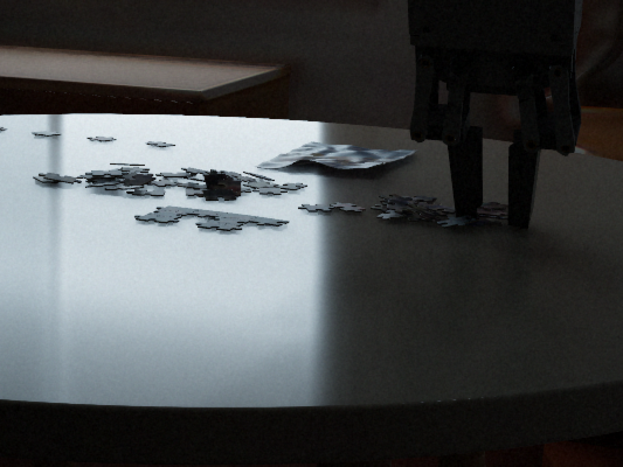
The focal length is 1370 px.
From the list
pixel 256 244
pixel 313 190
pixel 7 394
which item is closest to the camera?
pixel 7 394

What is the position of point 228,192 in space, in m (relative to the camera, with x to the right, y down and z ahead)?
(-0.053, -0.027, 0.874)

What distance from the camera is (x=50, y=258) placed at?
27.56 inches

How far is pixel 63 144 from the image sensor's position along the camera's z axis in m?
1.070

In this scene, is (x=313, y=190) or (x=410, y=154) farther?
(x=410, y=154)

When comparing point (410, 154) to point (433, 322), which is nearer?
point (433, 322)

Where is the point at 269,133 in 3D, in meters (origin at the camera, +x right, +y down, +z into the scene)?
(-0.036, -0.086, 1.172)

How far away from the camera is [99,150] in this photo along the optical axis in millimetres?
1049

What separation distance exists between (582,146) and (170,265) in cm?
162.0

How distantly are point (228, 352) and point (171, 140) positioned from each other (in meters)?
0.573

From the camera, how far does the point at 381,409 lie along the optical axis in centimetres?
50.1

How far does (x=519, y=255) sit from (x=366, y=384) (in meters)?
0.252

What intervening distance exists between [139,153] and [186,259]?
0.345 meters

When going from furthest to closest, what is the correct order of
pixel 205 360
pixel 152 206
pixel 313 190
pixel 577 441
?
1. pixel 577 441
2. pixel 313 190
3. pixel 152 206
4. pixel 205 360

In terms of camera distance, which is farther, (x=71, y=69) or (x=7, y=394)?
(x=71, y=69)

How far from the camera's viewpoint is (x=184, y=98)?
2.358 m

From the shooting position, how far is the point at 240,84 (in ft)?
8.393

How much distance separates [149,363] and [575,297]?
0.233m

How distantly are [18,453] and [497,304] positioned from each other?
254 millimetres

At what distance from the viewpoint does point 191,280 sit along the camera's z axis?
2.190 feet

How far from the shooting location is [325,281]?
0.676 metres

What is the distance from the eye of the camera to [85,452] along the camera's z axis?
19.29 inches

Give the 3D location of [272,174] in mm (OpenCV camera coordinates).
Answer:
(-27, -42, 973)
